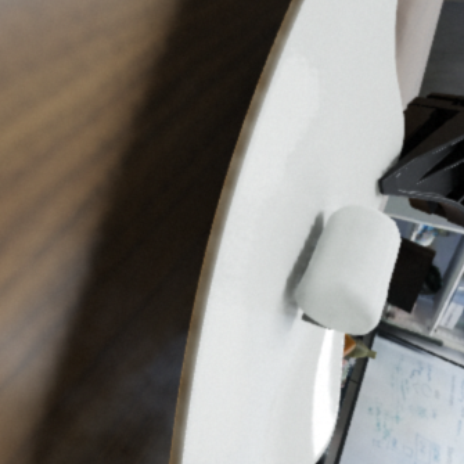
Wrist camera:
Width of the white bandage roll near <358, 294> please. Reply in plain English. The width of the white bandage roll near <358, 294> is 3.1 cm.
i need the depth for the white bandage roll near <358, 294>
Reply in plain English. Seen from the camera, the white bandage roll near <358, 294> lies at a depth of 12.7 cm.
